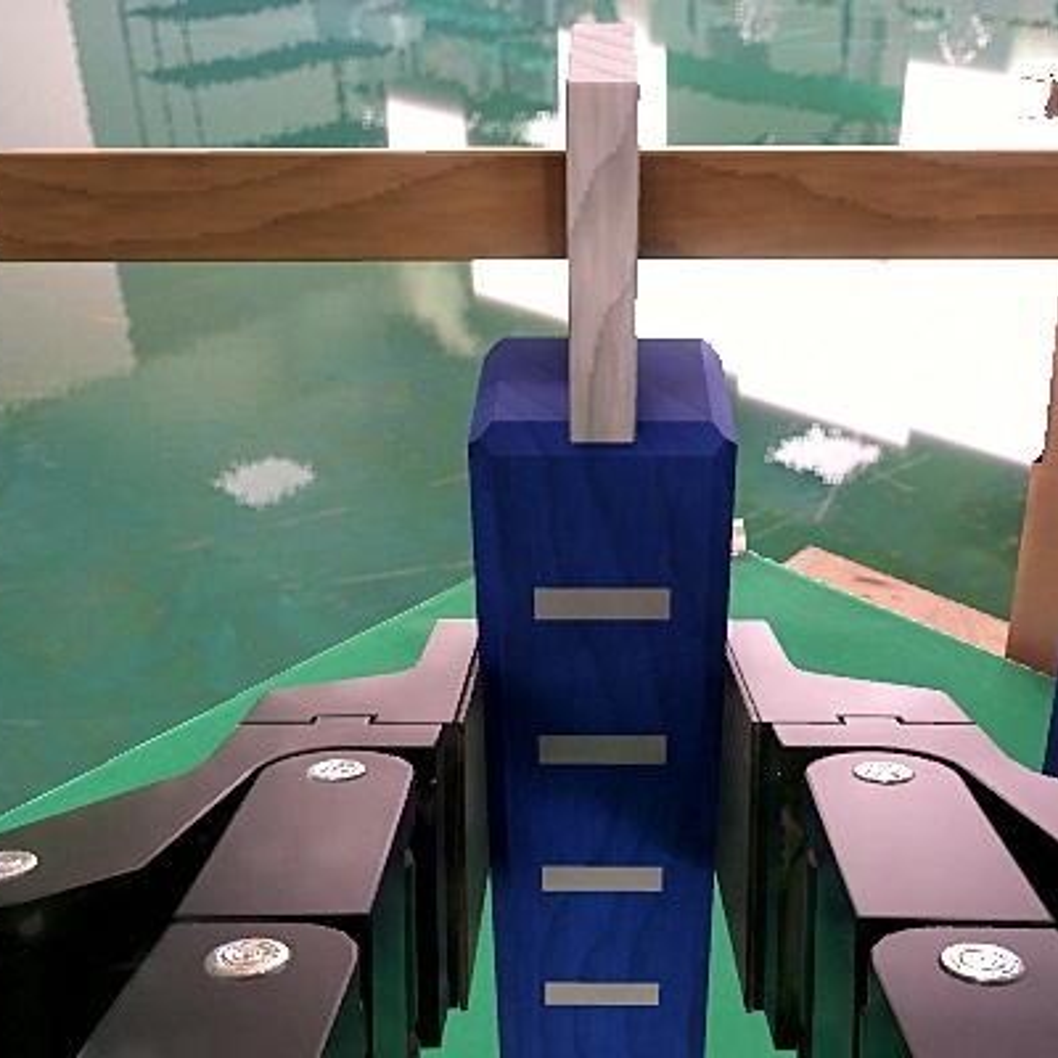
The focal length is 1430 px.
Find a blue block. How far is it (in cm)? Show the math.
Pixel: (593, 617)
Edge pixels: (473, 540), (732, 540)
Size in the image = 732 - 473 = 259 px
Physical size ≈ 2.1 cm
Depth = focal length * physical size / size in the image = 1430 * 2.1 / 259 = 11.6 cm
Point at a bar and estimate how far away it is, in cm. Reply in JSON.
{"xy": [1001, 181], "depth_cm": 10.5}
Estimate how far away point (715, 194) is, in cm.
10.6
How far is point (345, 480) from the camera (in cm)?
207.2
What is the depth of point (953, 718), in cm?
10.3
